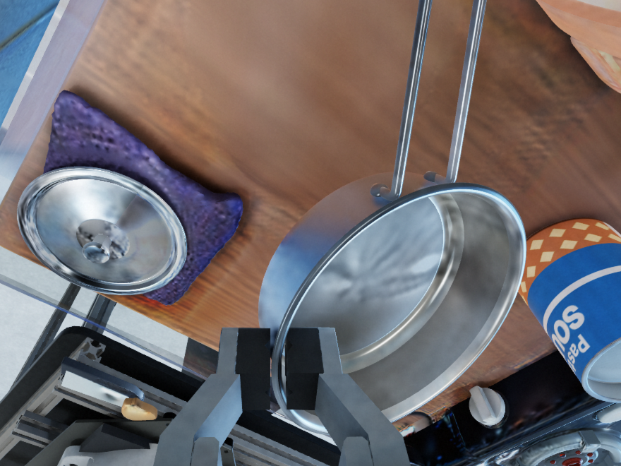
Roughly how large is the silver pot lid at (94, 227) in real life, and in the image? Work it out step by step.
True size ≈ 9.8 cm
Endpoints: (18, 202), (185, 258)
Apparent size = sqrt((185 - 18)^2 + (258 - 202)^2) = 176 px
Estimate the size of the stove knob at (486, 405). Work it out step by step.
True size ≈ 2.8 cm
Endpoints: (469, 405), (505, 405)
Apparent size = 505 - 469 = 36 px
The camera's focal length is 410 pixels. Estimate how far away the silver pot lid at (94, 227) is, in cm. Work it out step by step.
Depth = focal length * true size / apparent size = 410 * 9.8 / 176 = 22.8 cm
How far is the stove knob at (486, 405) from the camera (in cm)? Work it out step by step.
Depth = focal length * true size / apparent size = 410 * 2.8 / 36 = 31.9 cm
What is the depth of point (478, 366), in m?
0.34
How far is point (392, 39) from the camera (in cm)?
19.3
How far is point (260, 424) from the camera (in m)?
0.47
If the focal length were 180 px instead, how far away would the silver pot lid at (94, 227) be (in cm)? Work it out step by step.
Depth = focal length * true size / apparent size = 180 * 9.8 / 176 = 10.0 cm
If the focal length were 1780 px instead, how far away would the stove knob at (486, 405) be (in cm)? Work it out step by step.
Depth = focal length * true size / apparent size = 1780 * 2.8 / 36 = 138.4 cm
